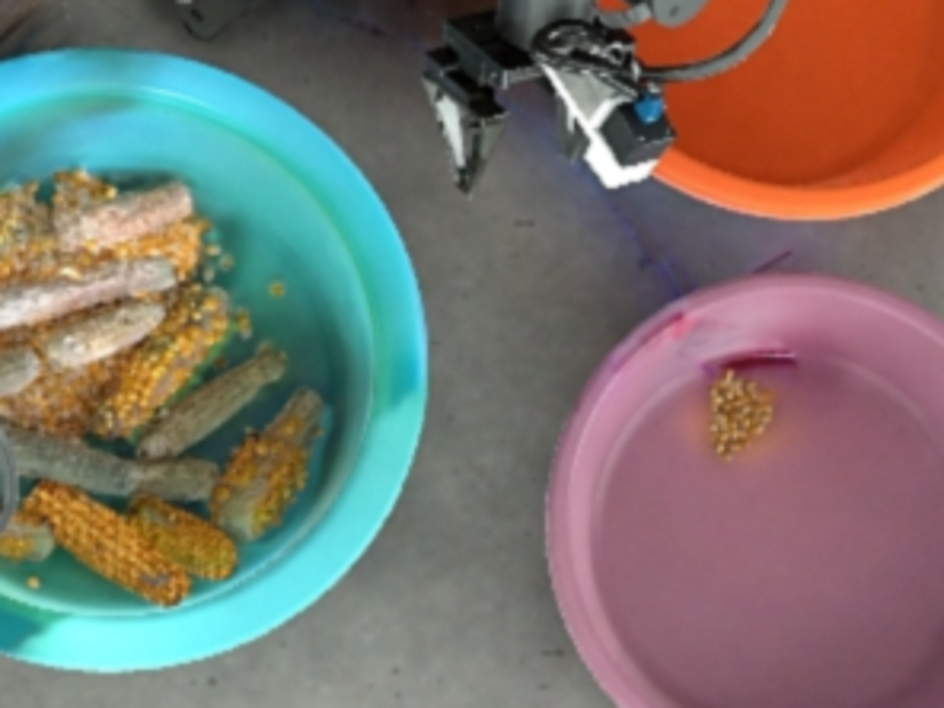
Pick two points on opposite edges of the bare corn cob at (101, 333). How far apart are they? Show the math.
Real size ≈ 9.1 cm
Endpoints: (41, 353), (165, 312)
Size in the image = √((165 - 41)² + (353 - 312)²) = 131 px
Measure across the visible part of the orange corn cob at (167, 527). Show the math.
Real size ≈ 8.9 cm
Endpoints: (128, 501), (232, 570)
Size in the image = √((232 - 128)² + (570 - 501)²) = 125 px
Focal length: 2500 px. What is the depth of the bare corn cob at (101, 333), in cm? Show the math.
Depth = focal length × real size / size in the image = 2500 × 9.1 / 131 = 173.7 cm
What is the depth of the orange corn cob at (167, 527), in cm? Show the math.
Depth = focal length × real size / size in the image = 2500 × 8.9 / 125 = 178.0 cm
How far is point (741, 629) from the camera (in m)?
1.83
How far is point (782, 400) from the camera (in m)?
1.86
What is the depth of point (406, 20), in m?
1.86
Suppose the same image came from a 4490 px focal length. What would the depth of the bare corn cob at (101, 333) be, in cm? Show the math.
Depth = focal length × real size / size in the image = 4490 × 9.1 / 131 = 311.9 cm
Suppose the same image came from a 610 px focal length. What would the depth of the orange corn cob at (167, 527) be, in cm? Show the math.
Depth = focal length × real size / size in the image = 610 × 8.9 / 125 = 43.4 cm
